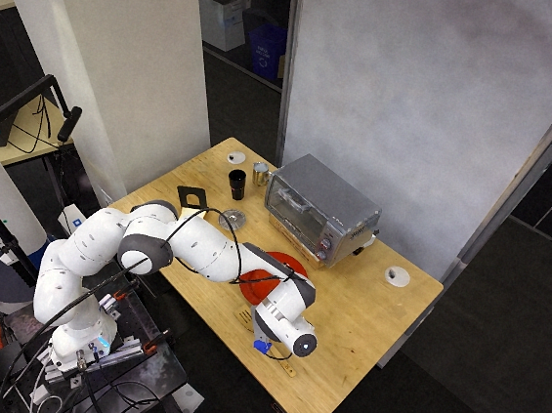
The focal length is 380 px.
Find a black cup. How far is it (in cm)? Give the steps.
Position in the image: (239, 179)
Opposite edges: (237, 168), (237, 199)
Apparent size = 199 − 168 = 31 px
True size ≈ 13.6 cm
Depth = focal length × true size ÷ apparent size = 380 × 13.6 ÷ 31 = 166.7 cm
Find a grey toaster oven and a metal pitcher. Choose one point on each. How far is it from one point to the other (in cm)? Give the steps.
Grey toaster oven: pixel (321, 223), depth ≈ 132.9 cm
Metal pitcher: pixel (261, 174), depth ≈ 170.1 cm
Offset across the image ≈ 29.5 cm
Depth offset = 170.1 − 132.9 = 37.2 cm
Distance = √(offset across the image² + depth offset²) = √(29.5² + 37.2²) = 47.5 cm
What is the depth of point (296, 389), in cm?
119.6
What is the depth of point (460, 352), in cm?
207.8
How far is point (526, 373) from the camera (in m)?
2.005
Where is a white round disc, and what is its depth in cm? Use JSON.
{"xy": [398, 279], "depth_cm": 143.3}
